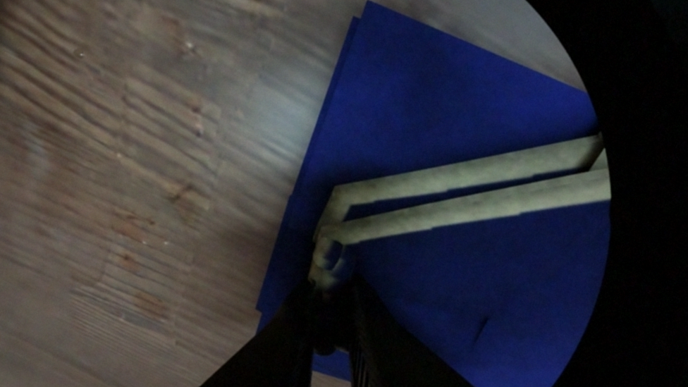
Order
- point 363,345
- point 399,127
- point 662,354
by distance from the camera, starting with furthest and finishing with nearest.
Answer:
point 399,127
point 363,345
point 662,354

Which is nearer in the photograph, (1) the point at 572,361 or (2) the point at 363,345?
(1) the point at 572,361

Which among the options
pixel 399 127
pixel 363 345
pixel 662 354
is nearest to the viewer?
pixel 662 354

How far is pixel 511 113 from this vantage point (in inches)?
3.06

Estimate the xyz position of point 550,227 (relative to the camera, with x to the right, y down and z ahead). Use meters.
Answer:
(0.058, 0.010, 0.075)

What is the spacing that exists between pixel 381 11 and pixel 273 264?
4.58 inches

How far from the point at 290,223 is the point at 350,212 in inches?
1.15

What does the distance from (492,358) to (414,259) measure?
5.2 centimetres

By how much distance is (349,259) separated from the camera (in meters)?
0.094

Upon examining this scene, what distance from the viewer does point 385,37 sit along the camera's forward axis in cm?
7.5

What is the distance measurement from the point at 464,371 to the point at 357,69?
0.400ft

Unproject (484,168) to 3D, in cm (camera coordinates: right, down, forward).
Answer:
(4.3, -0.7, 8.0)

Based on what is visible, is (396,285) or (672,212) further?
(396,285)

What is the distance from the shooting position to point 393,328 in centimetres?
6.3

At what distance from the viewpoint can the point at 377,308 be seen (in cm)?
7.3

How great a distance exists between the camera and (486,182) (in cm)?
8.2

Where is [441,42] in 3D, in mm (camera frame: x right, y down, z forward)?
(28, -43, 75)

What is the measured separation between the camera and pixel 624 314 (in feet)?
0.040

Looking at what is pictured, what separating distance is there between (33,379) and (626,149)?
409mm

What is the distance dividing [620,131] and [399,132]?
7.5 centimetres

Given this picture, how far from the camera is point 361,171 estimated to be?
93 millimetres

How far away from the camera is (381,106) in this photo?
0.083 metres

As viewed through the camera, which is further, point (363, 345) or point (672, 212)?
point (363, 345)
